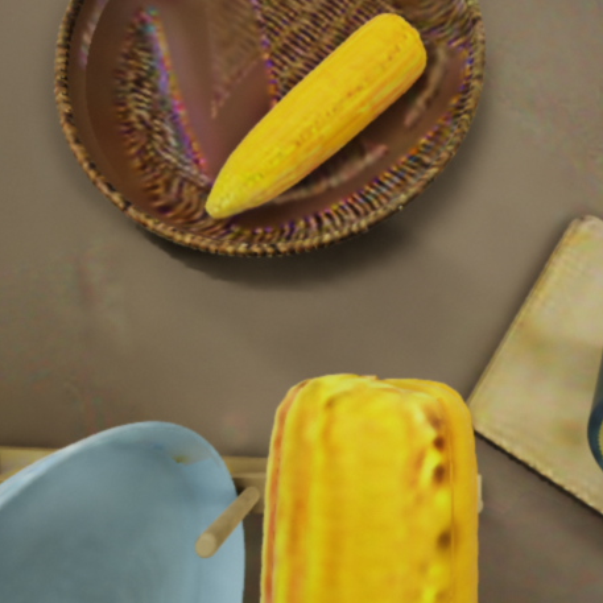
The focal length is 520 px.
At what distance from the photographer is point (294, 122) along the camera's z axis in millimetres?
307

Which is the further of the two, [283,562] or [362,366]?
[362,366]

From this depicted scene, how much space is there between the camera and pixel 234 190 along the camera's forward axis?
0.319 m

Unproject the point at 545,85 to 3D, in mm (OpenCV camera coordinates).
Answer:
(180, -160, 345)

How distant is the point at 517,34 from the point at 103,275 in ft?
1.130

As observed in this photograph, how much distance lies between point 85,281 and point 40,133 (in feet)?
0.377

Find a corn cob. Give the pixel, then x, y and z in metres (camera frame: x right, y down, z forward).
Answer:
(354, 507), at (0.011, 0.040, 0.108)

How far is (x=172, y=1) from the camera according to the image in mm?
379

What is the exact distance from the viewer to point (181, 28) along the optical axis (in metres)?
0.376

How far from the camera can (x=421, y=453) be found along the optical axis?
10.9 centimetres

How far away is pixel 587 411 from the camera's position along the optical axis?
0.307 m

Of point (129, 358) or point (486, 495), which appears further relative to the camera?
point (129, 358)

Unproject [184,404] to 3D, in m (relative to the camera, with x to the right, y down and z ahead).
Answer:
(-0.071, 0.063, 0.355)

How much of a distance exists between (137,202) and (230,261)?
68 millimetres

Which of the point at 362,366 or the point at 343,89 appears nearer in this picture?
the point at 343,89

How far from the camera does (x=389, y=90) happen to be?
1.030 ft

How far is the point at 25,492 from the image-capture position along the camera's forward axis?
0.197 meters

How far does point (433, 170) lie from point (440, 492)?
0.783ft
